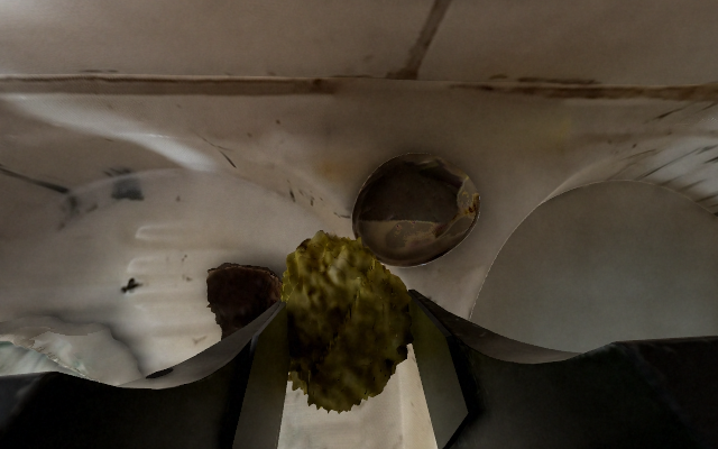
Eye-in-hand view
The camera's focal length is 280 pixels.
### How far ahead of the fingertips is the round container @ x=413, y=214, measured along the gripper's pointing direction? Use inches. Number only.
3

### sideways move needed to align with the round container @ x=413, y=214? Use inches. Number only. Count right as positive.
2

